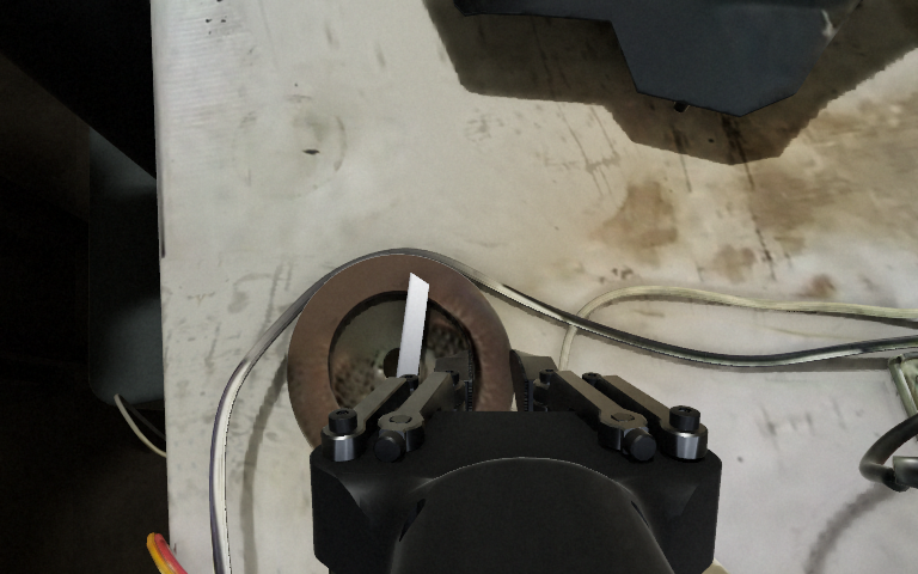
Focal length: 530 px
The lateral shift required before the jaws line up with the dark cord located at column 495, row 285 is 5 mm right.
The horizontal and vertical correction to target the cream cord located at column 889, row 315 is 209 mm right and 10 mm up.
The end-effector-frame vertical offset from the gripper line to the dark cord located at column 495, row 285 comes out to 24 mm up.
Along where the gripper points, the separation between its tips and the dark cord located at column 495, row 285 is 49 mm.
